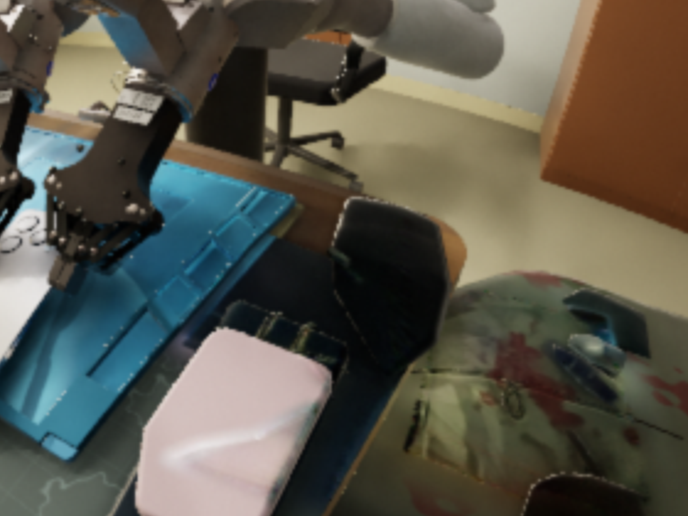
The estimated distance from the black pouch @ (394, 318) to the pink phone @ (224, 448) is 150 mm.
The estimated distance from the surface at (13, 433) to the surface at (404, 296) is 268 mm.
The estimated distance from the surface at (347, 303) to the surface at (620, 345) is 720 mm.
The estimated distance from the surface at (67, 340) to the surface at (573, 423) is 706 mm.
In camera coordinates, the black pouch @ (394, 318) has a depth of 359 mm.
Measured from the camera, the pink phone @ (224, 448) is 254 mm away.
In camera coordinates, the surface at (620, 345) has a depth of 881 mm.
